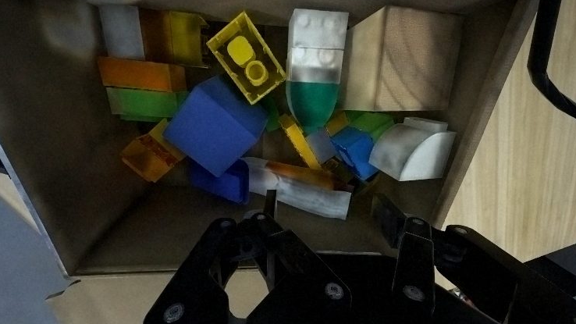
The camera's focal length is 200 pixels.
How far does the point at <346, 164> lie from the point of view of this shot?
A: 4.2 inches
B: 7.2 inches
B
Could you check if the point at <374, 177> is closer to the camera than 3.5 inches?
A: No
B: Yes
A
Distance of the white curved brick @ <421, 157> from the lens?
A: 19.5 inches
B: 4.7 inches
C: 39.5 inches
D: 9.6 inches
B
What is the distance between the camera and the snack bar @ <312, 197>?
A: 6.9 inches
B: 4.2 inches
A
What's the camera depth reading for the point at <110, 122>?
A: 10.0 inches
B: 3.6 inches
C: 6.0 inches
C
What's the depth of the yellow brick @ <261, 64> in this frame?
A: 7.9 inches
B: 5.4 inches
B
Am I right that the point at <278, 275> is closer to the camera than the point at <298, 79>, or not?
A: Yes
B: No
A
